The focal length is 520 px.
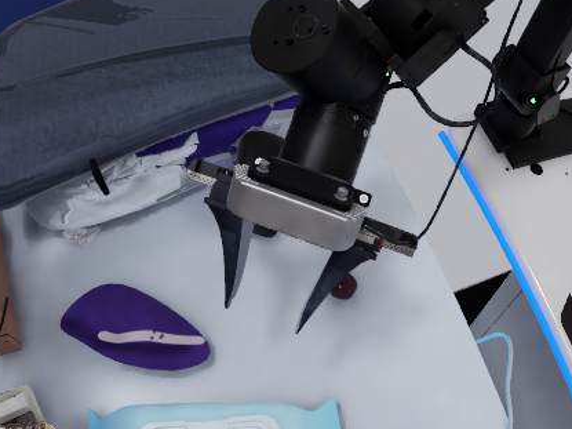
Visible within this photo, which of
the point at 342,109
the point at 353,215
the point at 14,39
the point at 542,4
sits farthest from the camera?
the point at 14,39

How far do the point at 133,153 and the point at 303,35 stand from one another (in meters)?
0.274

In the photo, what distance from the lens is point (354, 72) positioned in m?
0.316

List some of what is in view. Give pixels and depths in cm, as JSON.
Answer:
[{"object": "dark grey case", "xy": [115, 75], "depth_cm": 49.8}]

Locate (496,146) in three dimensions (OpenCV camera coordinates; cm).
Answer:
(26.1, -8.8, 60.6)

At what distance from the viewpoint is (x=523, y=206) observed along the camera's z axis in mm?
582

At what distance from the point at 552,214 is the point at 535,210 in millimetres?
23

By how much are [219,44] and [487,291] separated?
93.2 centimetres

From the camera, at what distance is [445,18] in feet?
1.059

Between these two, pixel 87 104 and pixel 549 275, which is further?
pixel 549 275

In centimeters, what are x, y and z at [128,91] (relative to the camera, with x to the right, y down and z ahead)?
(-15.3, -12.3, 48.7)

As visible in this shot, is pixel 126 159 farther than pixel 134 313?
Yes

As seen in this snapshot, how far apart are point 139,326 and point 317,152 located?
0.763 ft

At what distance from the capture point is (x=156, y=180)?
1.722 feet

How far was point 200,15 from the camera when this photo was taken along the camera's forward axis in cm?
54.7

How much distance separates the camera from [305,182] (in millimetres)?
284

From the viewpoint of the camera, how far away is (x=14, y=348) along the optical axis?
45.4 cm

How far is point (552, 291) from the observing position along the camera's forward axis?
533 millimetres
